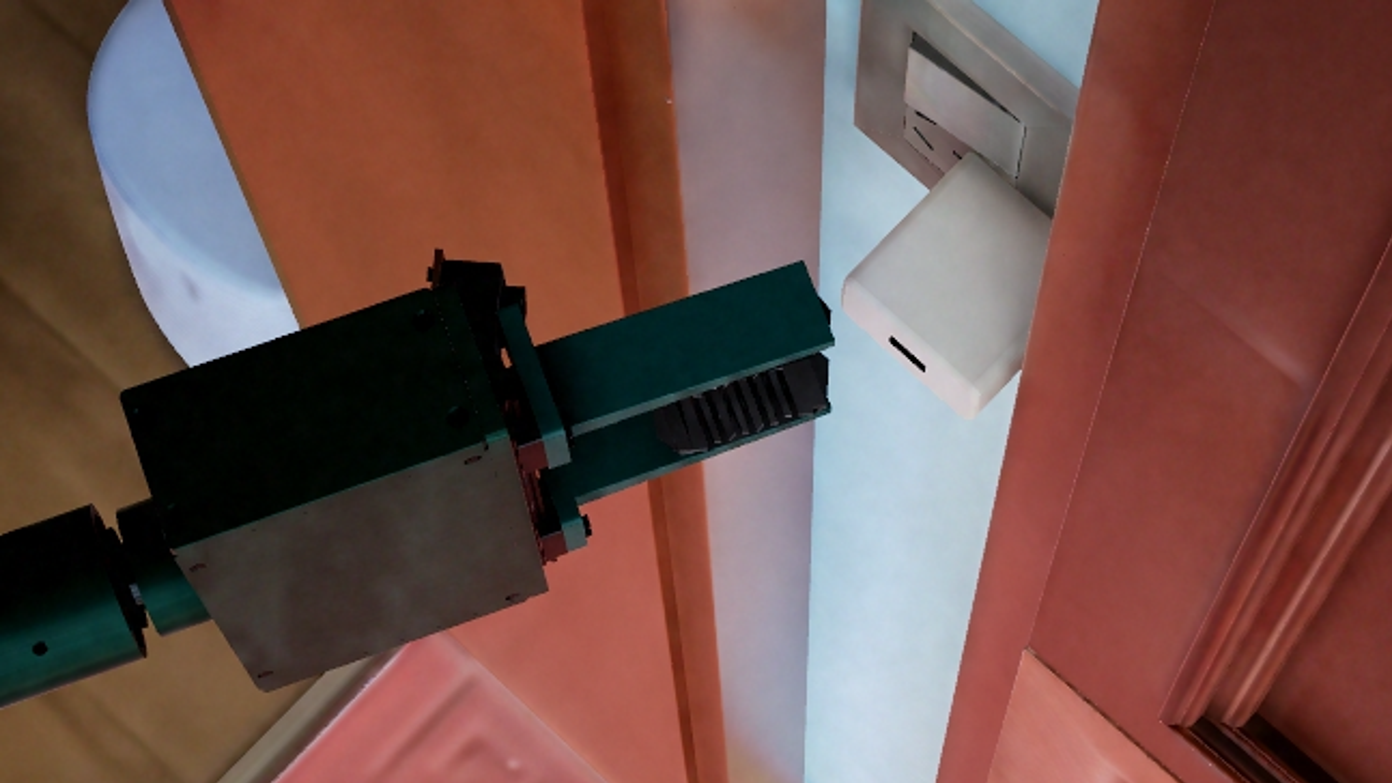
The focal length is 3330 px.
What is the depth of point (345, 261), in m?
1.375
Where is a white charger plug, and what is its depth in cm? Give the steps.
Location: (984, 254)
Opposite edges: (897, 361), (1040, 208)
Size in the image = √((1040 - 897)² + (361 - 208)²) = 209 px
Real size ≈ 5.7 cm
Distance from the camera = focal length × real size / size in the image = 3330 × 5.7 / 209 = 90.8 cm
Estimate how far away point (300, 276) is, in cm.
148.7
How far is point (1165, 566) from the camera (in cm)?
82.0
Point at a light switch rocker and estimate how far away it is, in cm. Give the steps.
Location: (943, 106)
Opposite edges: (908, 64), (1021, 160)
Size in the image = √((1021 - 908)² + (160 - 64)²) = 148 px
Real size ≈ 4.0 cm
Distance from the camera = focal length × real size / size in the image = 3330 × 4.0 / 148 = 90.0 cm
